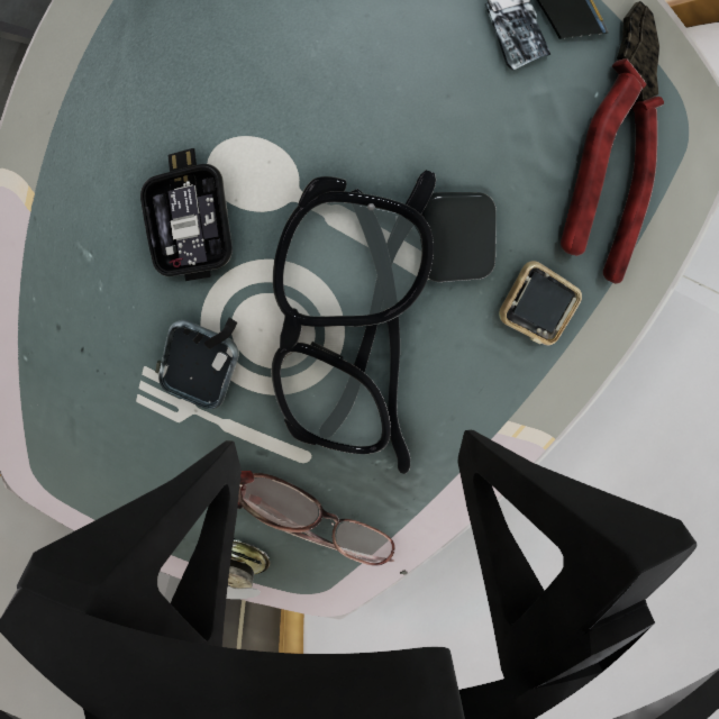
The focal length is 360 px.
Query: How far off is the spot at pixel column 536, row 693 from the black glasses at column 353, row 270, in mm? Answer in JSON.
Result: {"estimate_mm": 160}
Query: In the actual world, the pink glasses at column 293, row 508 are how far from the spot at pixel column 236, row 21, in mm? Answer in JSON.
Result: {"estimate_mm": 267}
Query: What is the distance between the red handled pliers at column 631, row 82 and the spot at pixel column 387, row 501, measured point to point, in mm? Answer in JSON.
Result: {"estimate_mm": 297}
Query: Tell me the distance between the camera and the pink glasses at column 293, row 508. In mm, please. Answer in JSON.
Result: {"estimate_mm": 212}
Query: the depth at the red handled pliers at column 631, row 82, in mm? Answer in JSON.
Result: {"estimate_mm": 101}
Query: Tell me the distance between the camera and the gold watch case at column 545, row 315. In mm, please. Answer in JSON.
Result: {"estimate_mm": 166}
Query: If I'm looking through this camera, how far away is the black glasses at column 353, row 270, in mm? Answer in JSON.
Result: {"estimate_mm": 148}
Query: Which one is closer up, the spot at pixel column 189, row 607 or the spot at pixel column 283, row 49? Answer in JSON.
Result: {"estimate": "spot at pixel column 189, row 607"}
